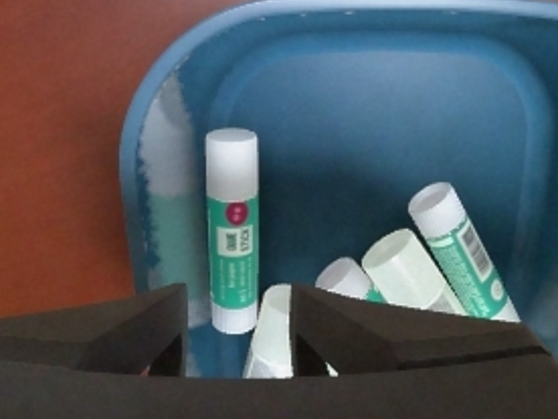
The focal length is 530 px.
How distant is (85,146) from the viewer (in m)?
0.207

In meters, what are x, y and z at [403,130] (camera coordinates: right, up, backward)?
(0.047, 0.029, -0.196)

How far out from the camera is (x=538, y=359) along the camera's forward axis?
0.050 meters

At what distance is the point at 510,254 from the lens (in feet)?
0.709

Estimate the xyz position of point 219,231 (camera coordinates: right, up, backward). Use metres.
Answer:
(-0.022, -0.008, -0.196)

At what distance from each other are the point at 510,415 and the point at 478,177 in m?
0.173

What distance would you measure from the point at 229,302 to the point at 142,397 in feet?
0.533

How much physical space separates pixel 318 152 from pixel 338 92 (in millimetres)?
24

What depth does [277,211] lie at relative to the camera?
211 millimetres

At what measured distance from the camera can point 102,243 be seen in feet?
0.738

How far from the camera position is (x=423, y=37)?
18.0cm

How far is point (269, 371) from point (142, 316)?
0.491 ft

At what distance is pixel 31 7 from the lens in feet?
0.603

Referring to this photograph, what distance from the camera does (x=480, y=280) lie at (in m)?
0.200

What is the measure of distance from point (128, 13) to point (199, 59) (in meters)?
0.062

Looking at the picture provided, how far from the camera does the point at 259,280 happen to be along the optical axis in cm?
22.4

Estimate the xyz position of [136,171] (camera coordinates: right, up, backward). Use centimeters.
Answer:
(-3.9, 1.0, -14.4)
